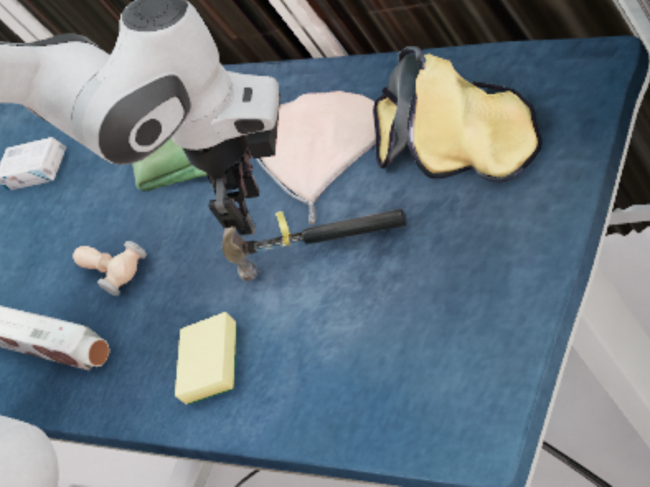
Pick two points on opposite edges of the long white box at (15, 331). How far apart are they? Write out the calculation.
True size ≈ 5.6 cm
Opposite edges: (11, 349), (22, 310)
Size in the image = sqrt((22 - 11)^2 + (349 - 310)^2) = 41 px
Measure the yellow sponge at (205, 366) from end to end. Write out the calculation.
True size ≈ 10.3 cm
Opposite edges: (203, 399), (210, 317)
Size in the image = sqrt((210 - 203)^2 + (399 - 317)^2) = 82 px
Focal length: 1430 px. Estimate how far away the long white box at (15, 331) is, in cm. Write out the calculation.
Depth = focal length * true size / size in the image = 1430 * 5.6 / 41 = 195.3 cm
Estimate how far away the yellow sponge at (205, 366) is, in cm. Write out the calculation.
Depth = focal length * true size / size in the image = 1430 * 10.3 / 82 = 179.6 cm
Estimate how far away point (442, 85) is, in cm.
175.1
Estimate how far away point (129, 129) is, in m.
1.456
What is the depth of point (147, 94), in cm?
146.5
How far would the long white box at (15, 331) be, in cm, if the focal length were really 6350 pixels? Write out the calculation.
Depth = focal length * true size / size in the image = 6350 * 5.6 / 41 = 867.3 cm
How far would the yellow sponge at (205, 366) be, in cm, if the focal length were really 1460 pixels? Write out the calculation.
Depth = focal length * true size / size in the image = 1460 * 10.3 / 82 = 183.4 cm
